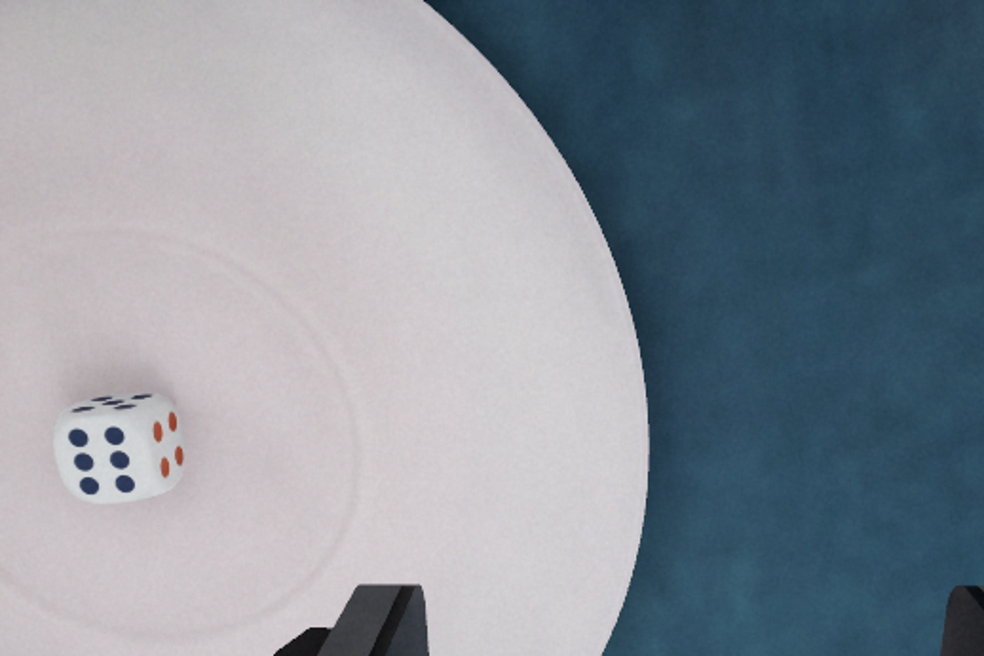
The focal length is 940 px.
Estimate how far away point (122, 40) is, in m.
0.163
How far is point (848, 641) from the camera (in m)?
0.219
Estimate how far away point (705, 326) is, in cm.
19.4
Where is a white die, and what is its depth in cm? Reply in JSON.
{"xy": [97, 432], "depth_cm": 17.3}
